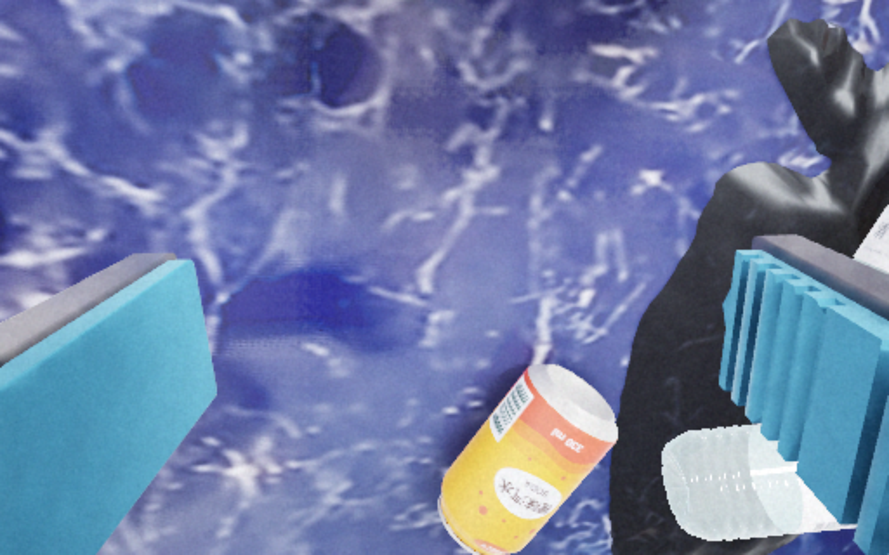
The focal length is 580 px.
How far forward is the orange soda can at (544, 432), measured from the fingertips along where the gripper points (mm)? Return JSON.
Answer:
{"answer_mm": 203}
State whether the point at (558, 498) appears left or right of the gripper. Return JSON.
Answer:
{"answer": "right"}
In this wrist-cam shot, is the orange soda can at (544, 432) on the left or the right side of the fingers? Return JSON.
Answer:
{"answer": "right"}
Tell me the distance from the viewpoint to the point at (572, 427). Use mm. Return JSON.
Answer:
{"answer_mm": 318}
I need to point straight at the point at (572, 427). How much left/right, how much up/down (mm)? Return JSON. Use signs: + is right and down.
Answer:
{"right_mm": 64, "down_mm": 148}
